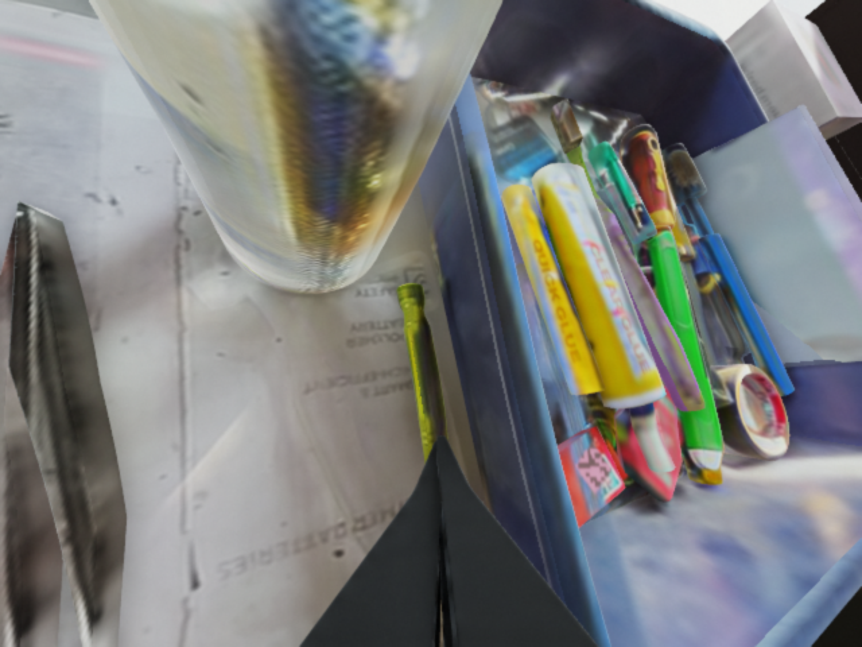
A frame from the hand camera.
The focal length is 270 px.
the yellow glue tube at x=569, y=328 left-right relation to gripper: Right
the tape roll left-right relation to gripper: Right
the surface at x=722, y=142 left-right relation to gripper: Right
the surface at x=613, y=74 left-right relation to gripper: Right
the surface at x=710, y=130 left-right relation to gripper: Right
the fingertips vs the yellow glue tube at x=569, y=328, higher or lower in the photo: Lower
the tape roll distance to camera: 172mm
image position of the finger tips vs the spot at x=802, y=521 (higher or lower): Higher
